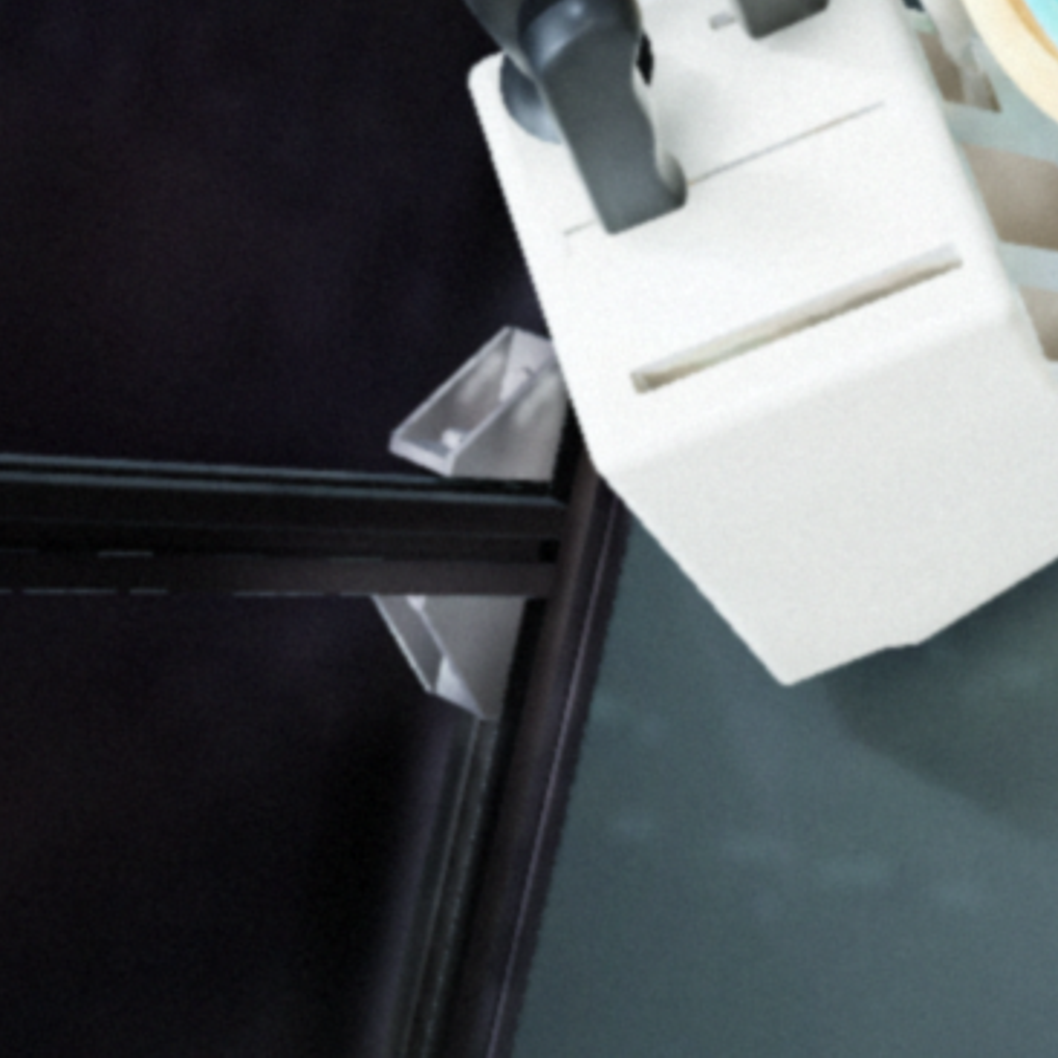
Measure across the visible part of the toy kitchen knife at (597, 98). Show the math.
True size ≈ 1.5 cm
Opposite edges: (549, 118), (644, 80)
Size in pixels = √((644 − 549)² + (118 − 80)²) = 102 px
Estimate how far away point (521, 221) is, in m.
0.43
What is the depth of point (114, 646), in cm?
54.9
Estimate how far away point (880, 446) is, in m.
0.44
